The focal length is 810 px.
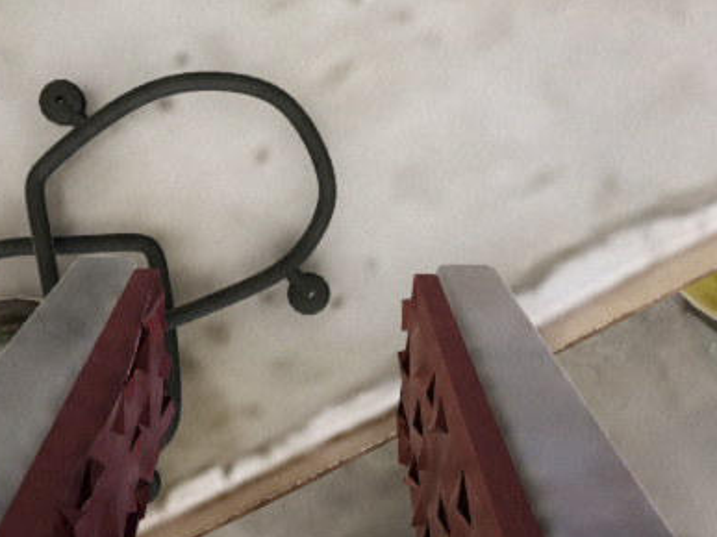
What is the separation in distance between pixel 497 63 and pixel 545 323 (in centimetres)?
3.7

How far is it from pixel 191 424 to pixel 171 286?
2.0cm

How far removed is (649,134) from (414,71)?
0.112 ft

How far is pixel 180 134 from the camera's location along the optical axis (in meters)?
0.110

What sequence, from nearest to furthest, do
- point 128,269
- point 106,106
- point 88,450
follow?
point 88,450
point 128,269
point 106,106

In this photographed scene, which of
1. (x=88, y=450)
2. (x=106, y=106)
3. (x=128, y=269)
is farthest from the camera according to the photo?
(x=106, y=106)

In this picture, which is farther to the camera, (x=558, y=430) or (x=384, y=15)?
(x=384, y=15)

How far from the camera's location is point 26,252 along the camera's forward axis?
10.6cm

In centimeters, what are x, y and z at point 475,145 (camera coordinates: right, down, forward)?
(1.6, -1.7, 11.5)

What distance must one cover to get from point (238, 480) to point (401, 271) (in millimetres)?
38

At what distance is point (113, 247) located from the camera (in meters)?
0.107

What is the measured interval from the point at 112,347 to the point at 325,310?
0.193 ft

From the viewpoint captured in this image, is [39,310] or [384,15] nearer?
[39,310]

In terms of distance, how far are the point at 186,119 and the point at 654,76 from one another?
6.5 centimetres

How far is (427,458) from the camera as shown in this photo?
60 mm

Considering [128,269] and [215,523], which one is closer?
[128,269]

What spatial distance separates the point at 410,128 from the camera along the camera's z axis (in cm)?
11.4

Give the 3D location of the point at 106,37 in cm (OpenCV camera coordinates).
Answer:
(-3.4, -3.1, 10.8)

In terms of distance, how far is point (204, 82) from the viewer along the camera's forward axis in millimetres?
107

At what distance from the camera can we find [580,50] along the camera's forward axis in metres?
0.116

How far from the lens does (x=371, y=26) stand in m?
0.112

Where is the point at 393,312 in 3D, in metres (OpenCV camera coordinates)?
(0.005, 0.006, 0.114)

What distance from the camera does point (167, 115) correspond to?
11.0 centimetres
